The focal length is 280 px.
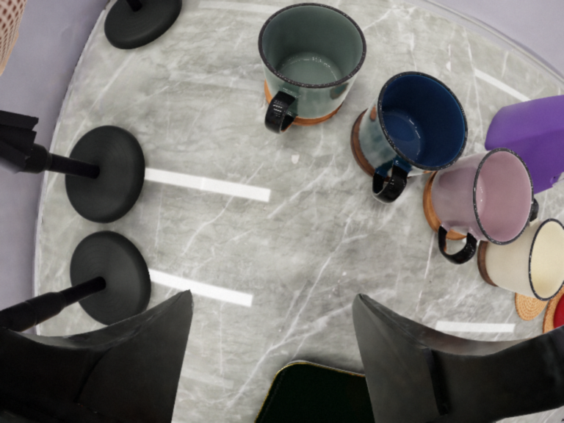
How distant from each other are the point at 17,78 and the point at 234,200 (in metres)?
0.340

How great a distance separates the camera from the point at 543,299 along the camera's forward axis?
0.203m

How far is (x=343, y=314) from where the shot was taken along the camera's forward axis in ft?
0.978

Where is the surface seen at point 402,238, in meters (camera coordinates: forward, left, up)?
(0.299, -0.135, -0.030)

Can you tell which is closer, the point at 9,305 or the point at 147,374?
the point at 147,374

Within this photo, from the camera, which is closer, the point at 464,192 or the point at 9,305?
the point at 464,192

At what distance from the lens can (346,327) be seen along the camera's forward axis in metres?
0.298

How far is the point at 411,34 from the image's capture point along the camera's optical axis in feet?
0.988

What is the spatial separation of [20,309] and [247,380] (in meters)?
0.255

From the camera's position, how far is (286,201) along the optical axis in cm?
29.8

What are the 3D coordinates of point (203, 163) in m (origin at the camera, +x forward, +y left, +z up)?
(0.297, 0.085, 0.052)

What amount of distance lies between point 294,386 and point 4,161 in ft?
1.146

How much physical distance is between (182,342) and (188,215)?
0.635 ft

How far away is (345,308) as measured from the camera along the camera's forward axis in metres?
0.298

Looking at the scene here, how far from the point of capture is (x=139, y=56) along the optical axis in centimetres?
29.6

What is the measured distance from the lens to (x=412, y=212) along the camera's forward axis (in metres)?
0.300
